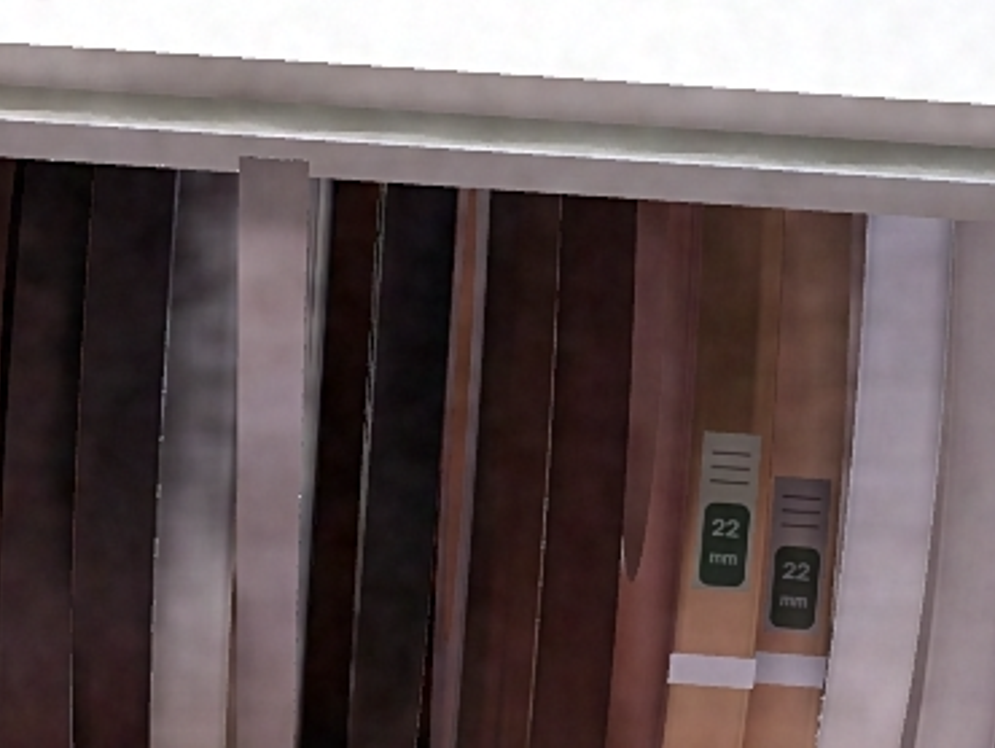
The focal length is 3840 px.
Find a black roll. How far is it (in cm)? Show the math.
Pixel: (393, 423)
Edge pixels: (363, 464), (440, 468)
Size in the image = √((440 - 363)² + (468 - 464)²) = 77 px
Physical size ≈ 2.3 cm
Distance from the camera = focal length · physical size / size in the image = 3840 · 2.3 / 77 = 114.7 cm
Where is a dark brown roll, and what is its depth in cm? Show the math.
Pixel: (103, 482)
Edge pixels: (77, 454), (160, 459)
Size in the image = √((160 - 77)² + (459 - 454)²) = 83 px
Physical size ≈ 2.4 cm
Distance from the camera = focal length · physical size / size in the image = 3840 · 2.4 / 83 = 111.0 cm
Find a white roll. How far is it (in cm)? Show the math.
Pixel: (875, 547)
Edge pixels: (842, 479), (935, 486)
Size in the image = √((935 - 842)² + (486 - 479)²) = 93 px
Physical size ≈ 2.5 cm
Distance from the camera = focal length · physical size / size in the image = 3840 · 2.5 / 93 = 103.2 cm
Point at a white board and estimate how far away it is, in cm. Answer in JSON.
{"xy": [160, 14], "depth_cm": 95.3}
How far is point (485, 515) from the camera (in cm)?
110.1
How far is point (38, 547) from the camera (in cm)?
112.8
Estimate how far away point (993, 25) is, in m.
0.942
